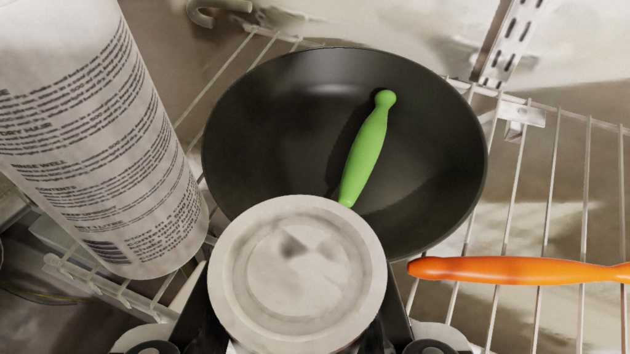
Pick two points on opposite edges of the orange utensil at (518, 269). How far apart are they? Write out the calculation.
Physical size ≈ 1.9 cm
Edge pixels: (517, 285), (519, 256)
Size in pixels = √((519 - 517)² + (285 - 256)²) = 29 px
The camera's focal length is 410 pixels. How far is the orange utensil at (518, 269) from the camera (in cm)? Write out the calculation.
Depth = focal length · physical size / size in pixels = 410 · 1.9 / 29 = 26.9 cm
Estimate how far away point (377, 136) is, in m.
0.302
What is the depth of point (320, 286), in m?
0.098
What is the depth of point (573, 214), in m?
0.500
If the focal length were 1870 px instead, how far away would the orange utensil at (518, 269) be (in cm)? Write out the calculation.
Depth = focal length · physical size / size in pixels = 1870 · 1.9 / 29 = 122.5 cm
